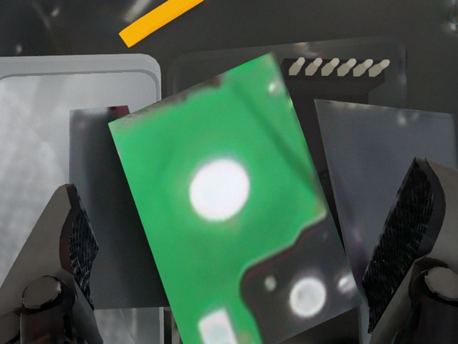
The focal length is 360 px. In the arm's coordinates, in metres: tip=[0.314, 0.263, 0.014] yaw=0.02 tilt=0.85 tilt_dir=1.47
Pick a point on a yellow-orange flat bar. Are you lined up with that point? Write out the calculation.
Yellow-orange flat bar: at (145, 22)
Going straight down, the gripper lands at: (234, 174)
Error right in the image ≈ -0.041 m
Error up in the image ≈ 0.085 m
Image right, in the arm's axes = (cos(yaw), sin(yaw)) = (cos(0.02), sin(0.02)) = (1.000, 0.020)
Image up, in the arm's axes = (-sin(yaw), cos(yaw)) = (-0.020, 1.000)
Move = error right × image right + error up × image up = -0.041 × (1.000, 0.020) + 0.085 × (-0.020, 1.000) = (-0.043, 0.084) m
Target = tip + move = (0.314, 0.263) + (-0.043, 0.084) = (0.271, 0.347) m
Distance to move = √((-0.043)² + 0.084²) = 0.094 m
Lined up (within 0.02 m)? 0.094 ≥ 0.02, so no
